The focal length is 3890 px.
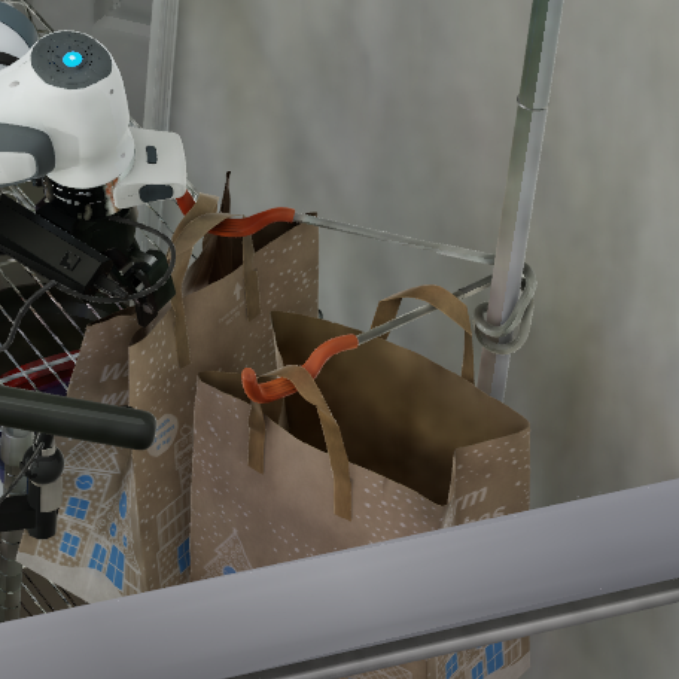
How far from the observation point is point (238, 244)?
12.770 ft

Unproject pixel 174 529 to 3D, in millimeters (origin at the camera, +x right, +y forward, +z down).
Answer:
(-164, 3882, 190)

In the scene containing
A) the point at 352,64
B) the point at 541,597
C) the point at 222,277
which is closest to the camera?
the point at 541,597

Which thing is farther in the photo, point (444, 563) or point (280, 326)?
point (280, 326)

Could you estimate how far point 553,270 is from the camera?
4.017m

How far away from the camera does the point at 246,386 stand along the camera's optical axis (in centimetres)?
356.7

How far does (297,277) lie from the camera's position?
12.832 feet

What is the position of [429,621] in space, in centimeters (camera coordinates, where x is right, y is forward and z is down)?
(4.5, 193.2, 14.0)

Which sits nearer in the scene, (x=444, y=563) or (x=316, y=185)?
(x=444, y=563)

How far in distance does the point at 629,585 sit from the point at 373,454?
1922mm

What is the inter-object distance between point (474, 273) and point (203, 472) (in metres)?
0.539

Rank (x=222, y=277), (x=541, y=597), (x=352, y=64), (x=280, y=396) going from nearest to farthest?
1. (x=541, y=597)
2. (x=280, y=396)
3. (x=222, y=277)
4. (x=352, y=64)

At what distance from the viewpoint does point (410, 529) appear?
3634 mm

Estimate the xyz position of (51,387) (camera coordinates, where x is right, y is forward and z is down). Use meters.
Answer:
(-0.334, 4.496, 0.056)

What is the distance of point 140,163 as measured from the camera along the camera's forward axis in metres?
3.521

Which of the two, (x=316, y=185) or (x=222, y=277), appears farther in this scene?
(x=316, y=185)

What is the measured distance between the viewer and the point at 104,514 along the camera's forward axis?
12.824ft

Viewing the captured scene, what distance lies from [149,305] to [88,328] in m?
0.137

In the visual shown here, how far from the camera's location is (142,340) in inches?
146.59

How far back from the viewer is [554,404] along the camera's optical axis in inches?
160.54

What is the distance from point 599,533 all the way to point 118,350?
6.003ft

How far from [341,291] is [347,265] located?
0.151 ft

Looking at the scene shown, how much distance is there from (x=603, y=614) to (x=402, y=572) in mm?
153
